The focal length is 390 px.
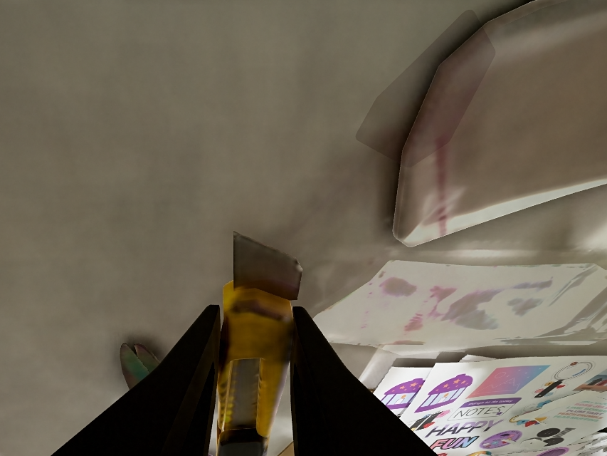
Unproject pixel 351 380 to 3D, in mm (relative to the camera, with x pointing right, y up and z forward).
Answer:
(9, -28, 73)

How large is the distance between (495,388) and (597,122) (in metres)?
0.198

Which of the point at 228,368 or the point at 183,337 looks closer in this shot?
the point at 183,337

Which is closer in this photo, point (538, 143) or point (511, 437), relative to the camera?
point (538, 143)

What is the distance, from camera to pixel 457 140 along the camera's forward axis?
4.81 inches

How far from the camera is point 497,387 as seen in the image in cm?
26.4

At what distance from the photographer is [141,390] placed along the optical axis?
0.065 m

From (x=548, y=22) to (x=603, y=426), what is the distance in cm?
36.8

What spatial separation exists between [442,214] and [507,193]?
2.4cm

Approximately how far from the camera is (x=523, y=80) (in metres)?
0.112

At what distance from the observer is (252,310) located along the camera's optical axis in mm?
93

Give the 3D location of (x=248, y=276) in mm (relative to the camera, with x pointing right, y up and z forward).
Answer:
(-13, -12, 94)

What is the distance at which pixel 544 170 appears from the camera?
0.138 m

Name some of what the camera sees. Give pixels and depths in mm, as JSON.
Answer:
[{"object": "blotchy white sheet", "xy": [432, 306], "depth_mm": 187}, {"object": "yellow utility knife", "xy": [255, 331], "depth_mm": 98}]

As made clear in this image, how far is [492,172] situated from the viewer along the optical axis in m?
0.134

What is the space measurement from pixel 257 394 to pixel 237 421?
19 millimetres

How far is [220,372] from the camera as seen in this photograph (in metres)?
0.107

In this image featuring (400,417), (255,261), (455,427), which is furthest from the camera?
(455,427)
